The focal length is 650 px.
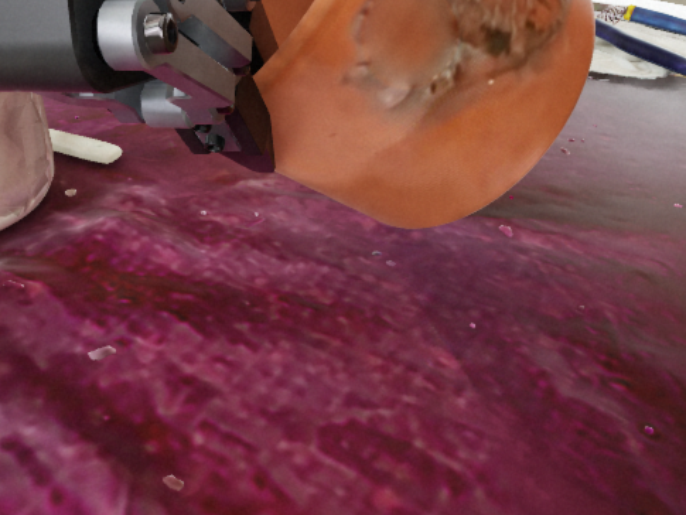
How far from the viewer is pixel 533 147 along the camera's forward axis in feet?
0.68

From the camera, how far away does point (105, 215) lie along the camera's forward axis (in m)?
0.27

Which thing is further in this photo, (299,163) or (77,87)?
(299,163)

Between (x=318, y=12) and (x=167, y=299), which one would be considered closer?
(x=318, y=12)

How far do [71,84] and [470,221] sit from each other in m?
0.25

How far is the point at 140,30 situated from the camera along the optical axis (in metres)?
0.09

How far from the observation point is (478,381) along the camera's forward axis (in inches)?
8.84

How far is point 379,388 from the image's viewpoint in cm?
21.5

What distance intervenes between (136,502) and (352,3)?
13.6cm

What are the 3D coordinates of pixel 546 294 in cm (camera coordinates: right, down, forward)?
(8.2, 1.5, 27.3)

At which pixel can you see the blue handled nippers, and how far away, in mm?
[630,43], 553 mm

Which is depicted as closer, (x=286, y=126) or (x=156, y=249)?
(x=286, y=126)

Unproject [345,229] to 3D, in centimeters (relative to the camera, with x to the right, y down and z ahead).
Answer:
(0.1, -1.3, 29.5)

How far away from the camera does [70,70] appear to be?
84mm

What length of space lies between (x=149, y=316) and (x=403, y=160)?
4.04 inches

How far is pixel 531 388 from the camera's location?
0.23 m

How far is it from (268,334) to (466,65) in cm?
11.0

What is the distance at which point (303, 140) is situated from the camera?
0.19 meters
